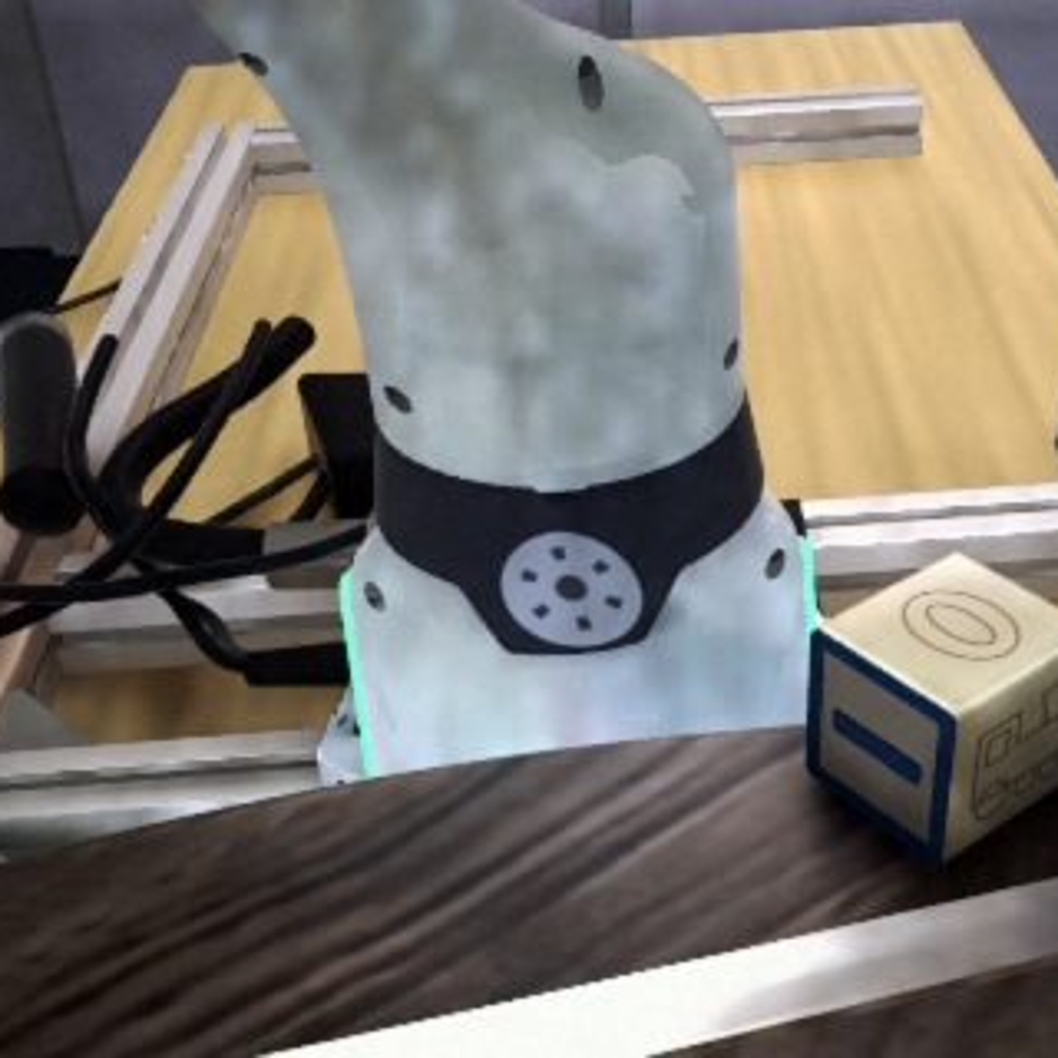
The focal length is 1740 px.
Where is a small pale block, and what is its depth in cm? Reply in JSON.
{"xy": [973, 732], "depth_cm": 24.0}
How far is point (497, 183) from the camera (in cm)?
42.4
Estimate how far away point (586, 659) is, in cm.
50.4
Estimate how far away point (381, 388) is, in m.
0.483
